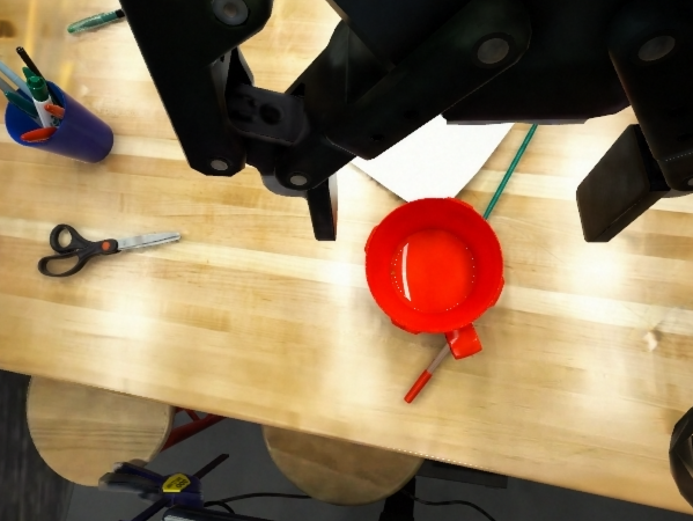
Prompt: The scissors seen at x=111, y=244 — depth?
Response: Roughly 59.2 cm from the viewpoint.

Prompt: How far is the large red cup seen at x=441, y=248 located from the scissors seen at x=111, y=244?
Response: It comes to 41.9 cm.

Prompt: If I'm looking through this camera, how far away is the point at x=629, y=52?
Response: Approximately 7.0 cm.

